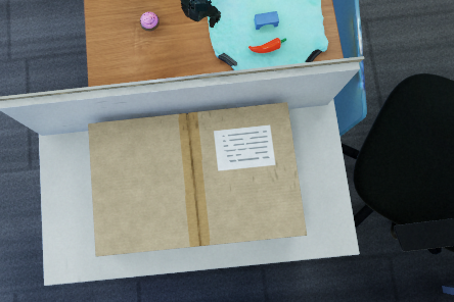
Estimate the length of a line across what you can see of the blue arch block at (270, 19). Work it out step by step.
Real span: about 6.3 cm
Edges: (254, 21), (279, 18)
Span in the image = sqrt((279 - 254)^2 + (21 - 18)^2) = 25 px
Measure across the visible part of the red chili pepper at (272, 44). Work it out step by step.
Real span: about 8.6 cm
Edges: (252, 51), (285, 41)
Span in the image = sqrt((285 - 252)^2 + (51 - 41)^2) = 34 px
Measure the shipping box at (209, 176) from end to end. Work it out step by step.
Real span: about 49.8 cm
Edges: (92, 189), (297, 168)
Span in the image = sqrt((297 - 92)^2 + (189 - 168)^2) = 206 px
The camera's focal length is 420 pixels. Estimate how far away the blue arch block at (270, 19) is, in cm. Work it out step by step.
Distance = focal length * real span / span in the image = 420 * 6.3 / 25 = 105.8 cm
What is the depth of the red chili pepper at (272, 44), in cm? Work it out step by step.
Distance = focal length * real span / span in the image = 420 * 8.6 / 34 = 106.2 cm
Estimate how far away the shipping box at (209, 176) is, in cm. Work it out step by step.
Distance = focal length * real span / span in the image = 420 * 49.8 / 206 = 101.5 cm
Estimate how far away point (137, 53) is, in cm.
109.9
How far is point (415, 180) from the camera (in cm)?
126.5
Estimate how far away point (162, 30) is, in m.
1.108
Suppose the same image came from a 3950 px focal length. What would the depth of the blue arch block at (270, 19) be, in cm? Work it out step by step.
Distance = focal length * real span / span in the image = 3950 * 6.3 / 25 = 995.4 cm
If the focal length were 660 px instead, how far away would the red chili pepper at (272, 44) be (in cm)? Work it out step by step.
Distance = focal length * real span / span in the image = 660 * 8.6 / 34 = 166.9 cm
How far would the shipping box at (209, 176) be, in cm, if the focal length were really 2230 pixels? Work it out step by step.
Distance = focal length * real span / span in the image = 2230 * 49.8 / 206 = 539.1 cm
